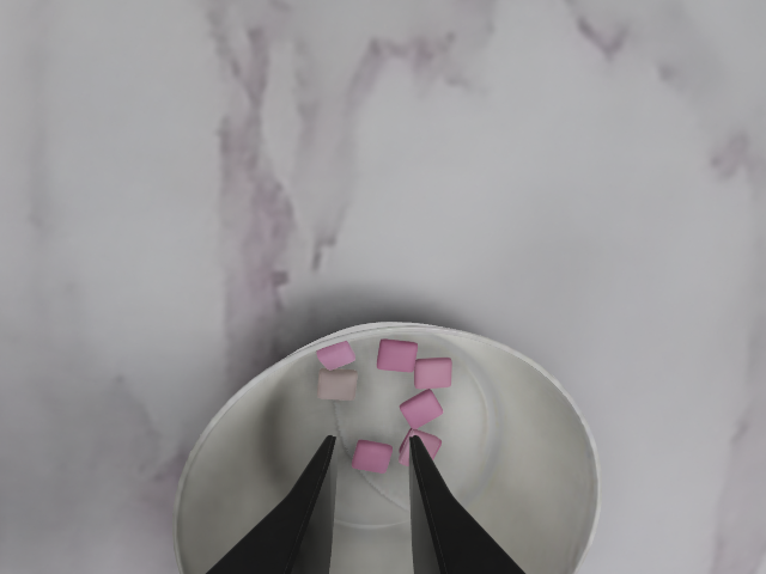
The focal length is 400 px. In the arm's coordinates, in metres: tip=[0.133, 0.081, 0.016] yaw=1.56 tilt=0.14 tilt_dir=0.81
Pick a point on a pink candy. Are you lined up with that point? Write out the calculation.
Pink candy: pixel (377, 463)
Spot straight below the gripper: (364, 389)
Gap right in the image ≈ 0.004 m
Gap up in the image ≈ -0.028 m
Image right, in the arm's axes = (cos(yaw), sin(yaw)) = (cos(1.56), sin(1.56)) = (0.011, 1.000)
Image up, in the arm's axes = (-sin(yaw), cos(yaw)) = (-1.000, 0.011)
Move = gap right · image right + gap up · image up = 0.004 · (0.011, 1.000) + (-0.028) · (-1.000, 0.011) = (0.028, 0.004) m
Target = tip + move = (0.133, 0.081) + (0.028, 0.004) = (0.161, 0.085) m
Distance to move = √(0.028² + 0.004²) = 0.028 m
Lined up (within 0.02 m)? 0.028 ≥ 0.02, so no
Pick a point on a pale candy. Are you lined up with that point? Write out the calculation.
Pale candy: pixel (344, 383)
Spot straight below the gripper: (364, 389)
Gap right in the image ≈ -0.008 m
Gap up in the image ≈ 0.006 m
Image right, in the arm's axes = (cos(yaw), sin(yaw)) = (cos(1.56), sin(1.56)) = (0.011, 1.000)
Image up, in the arm's axes = (-sin(yaw), cos(yaw)) = (-1.000, 0.011)
Move = gap right · image right + gap up · image up = -0.008 · (0.011, 1.000) + 0.006 · (-1.000, 0.011) = (-0.006, -0.008) m
Target = tip + move = (0.133, 0.081) + (-0.006, -0.008) = (0.127, 0.073) m
Distance to move = √((-0.006)² + (-0.008)²) = 0.010 m
Lined up (within 0.02 m)? 0.010 < 0.02, so yes
